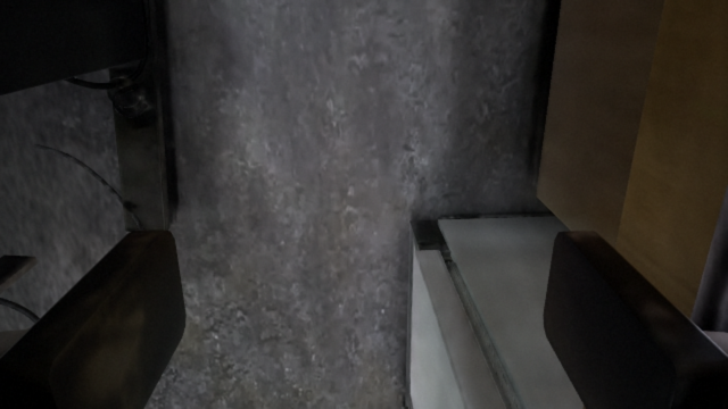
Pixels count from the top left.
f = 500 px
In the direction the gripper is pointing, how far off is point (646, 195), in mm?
40
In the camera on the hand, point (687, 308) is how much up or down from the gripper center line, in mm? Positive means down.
+21
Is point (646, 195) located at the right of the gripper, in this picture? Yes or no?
yes
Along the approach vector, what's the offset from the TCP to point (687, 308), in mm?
15
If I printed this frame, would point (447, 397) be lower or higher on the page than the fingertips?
lower
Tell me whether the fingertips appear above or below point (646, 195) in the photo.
below
